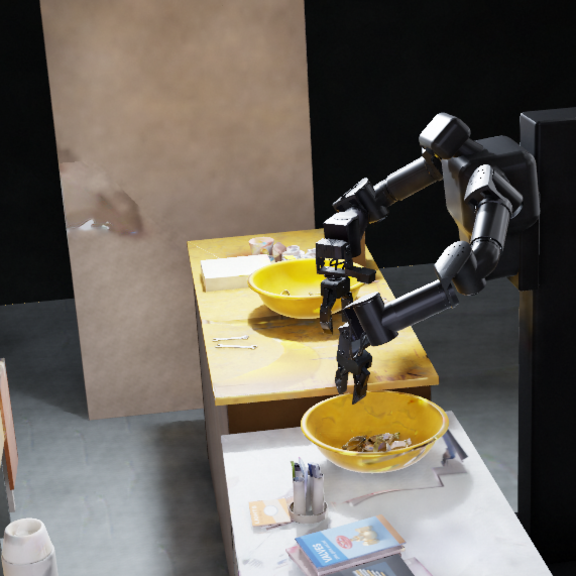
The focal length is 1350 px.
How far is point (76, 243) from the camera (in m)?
5.60
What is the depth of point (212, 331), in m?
4.25
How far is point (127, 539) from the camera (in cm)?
490.3
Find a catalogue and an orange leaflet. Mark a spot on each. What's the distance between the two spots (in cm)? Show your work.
Catalogue: at (367, 531), depth ≈ 316.5 cm
Orange leaflet: at (266, 510), depth ≈ 336.5 cm
Gap in the image plane ≈ 23.5 cm
Depth gap = 336.5 - 316.5 = 20.0 cm
Straight-line distance = sqrt(gap in the image plane^2 + depth gap^2) = sqrt(23.5^2 + 20.0^2) = 30.9 cm
